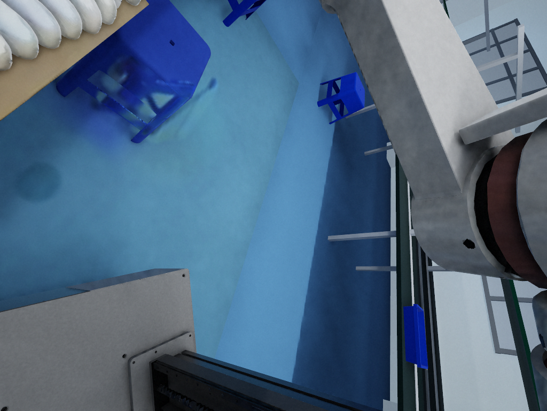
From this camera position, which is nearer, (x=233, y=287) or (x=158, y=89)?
(x=158, y=89)

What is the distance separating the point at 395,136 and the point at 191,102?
1487 mm

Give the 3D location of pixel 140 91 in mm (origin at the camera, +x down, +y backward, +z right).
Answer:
(-400, -920, -468)

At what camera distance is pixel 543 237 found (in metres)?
0.112

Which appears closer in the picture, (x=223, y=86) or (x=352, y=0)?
(x=352, y=0)

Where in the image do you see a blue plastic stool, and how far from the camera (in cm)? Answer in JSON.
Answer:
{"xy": [147, 60], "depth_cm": 82.1}

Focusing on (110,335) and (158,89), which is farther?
(158,89)

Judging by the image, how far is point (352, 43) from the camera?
0.184 m

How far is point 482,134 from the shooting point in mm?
143

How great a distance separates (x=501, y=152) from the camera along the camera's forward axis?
0.466 ft

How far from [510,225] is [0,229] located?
1167 millimetres

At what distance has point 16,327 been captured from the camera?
20.87 inches

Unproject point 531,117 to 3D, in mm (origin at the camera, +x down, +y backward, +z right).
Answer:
(-41, -122, 120)

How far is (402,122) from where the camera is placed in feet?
0.566

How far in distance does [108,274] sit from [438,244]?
1.153 m

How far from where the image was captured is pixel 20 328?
534 mm

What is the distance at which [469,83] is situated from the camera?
165 mm

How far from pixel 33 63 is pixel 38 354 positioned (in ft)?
1.876
